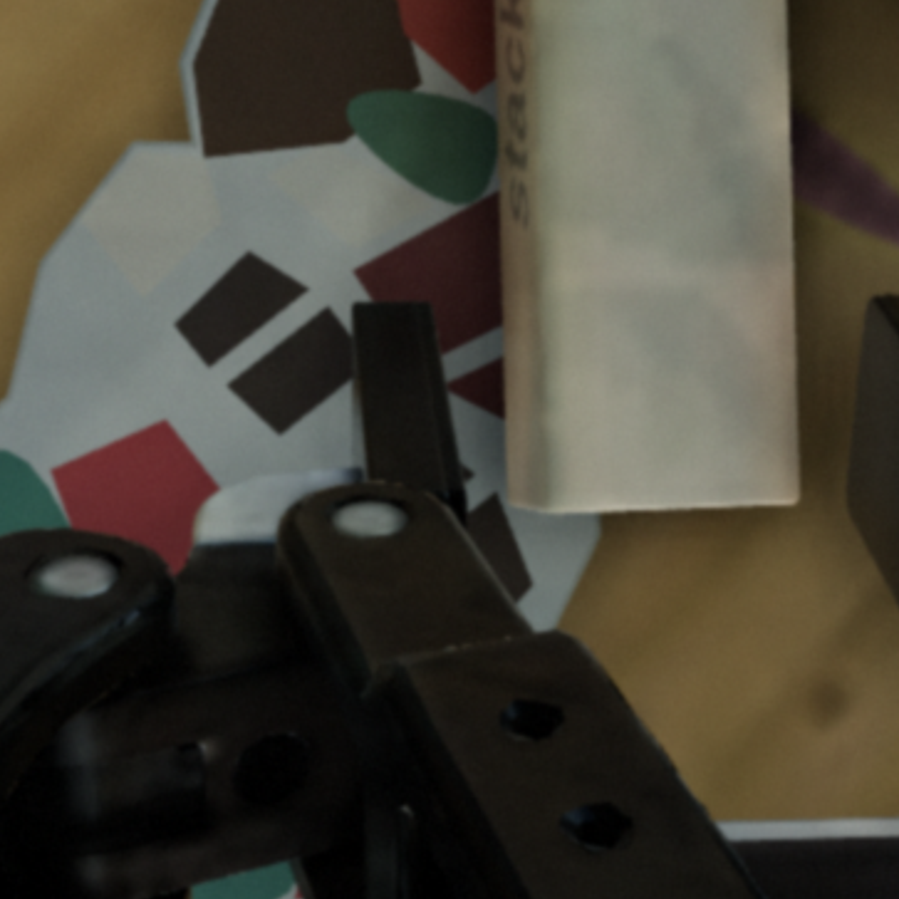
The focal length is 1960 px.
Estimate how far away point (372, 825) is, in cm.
10.8
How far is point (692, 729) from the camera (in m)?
0.192
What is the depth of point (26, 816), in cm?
12.4
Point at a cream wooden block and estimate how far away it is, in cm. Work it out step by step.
Pixel: (627, 30)
Edge pixels: (497, 90), (787, 83)
Apparent span = √((787 − 497)² + (90 − 83)²) = 290 px
True span ≈ 2.6 cm
Depth = focal length × true span / apparent span = 1960 × 2.6 / 290 = 17.6 cm
